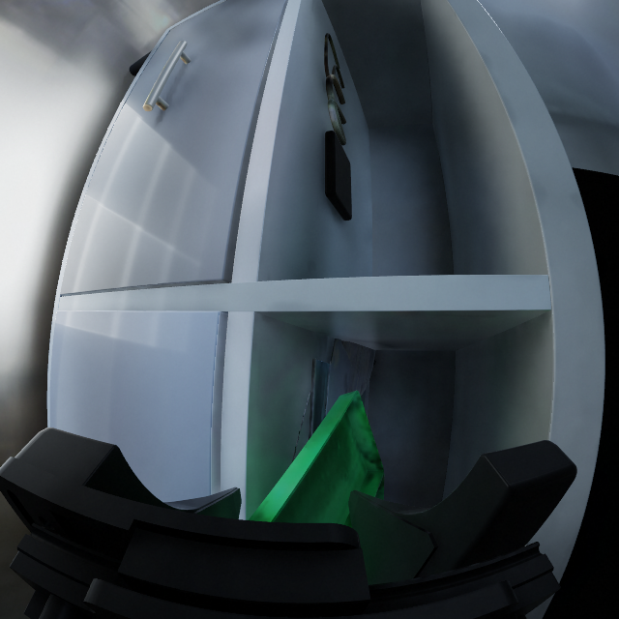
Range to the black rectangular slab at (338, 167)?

32.9 centimeters

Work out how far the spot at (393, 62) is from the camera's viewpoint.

46.5 centimeters

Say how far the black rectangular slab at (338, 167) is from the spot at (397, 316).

23.2 centimeters

